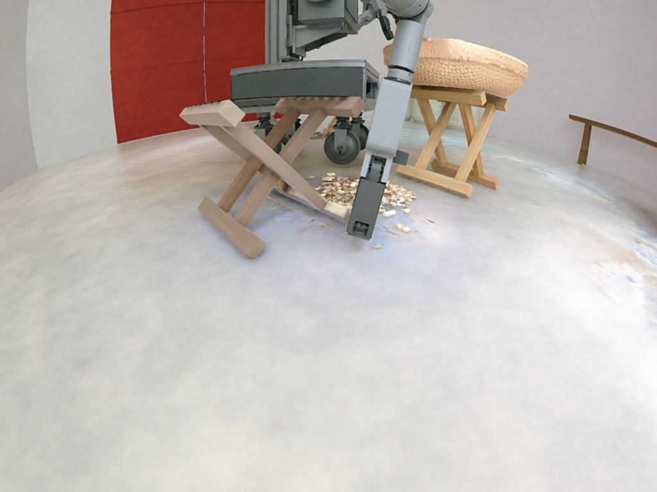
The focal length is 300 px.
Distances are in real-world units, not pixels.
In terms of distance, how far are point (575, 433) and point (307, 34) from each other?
1377 millimetres

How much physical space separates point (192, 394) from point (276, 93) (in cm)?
99.3

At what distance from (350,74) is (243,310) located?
837mm

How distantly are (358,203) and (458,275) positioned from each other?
213mm

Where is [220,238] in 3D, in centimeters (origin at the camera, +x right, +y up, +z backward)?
(-22.6, 1.5, -59.0)

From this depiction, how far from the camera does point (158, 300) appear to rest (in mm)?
404

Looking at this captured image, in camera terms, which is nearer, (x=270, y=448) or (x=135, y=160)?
(x=270, y=448)

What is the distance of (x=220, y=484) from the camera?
183 mm

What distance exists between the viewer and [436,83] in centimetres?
71.6

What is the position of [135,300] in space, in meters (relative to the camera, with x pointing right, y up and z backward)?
(-0.310, -0.087, -0.399)

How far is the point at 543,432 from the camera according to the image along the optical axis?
20.5cm

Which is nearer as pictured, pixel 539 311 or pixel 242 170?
pixel 539 311

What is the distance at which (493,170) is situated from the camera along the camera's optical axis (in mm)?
1260

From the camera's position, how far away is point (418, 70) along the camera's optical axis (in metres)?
0.703

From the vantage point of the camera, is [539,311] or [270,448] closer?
[270,448]

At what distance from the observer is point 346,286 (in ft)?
1.469

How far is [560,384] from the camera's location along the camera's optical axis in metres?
0.253
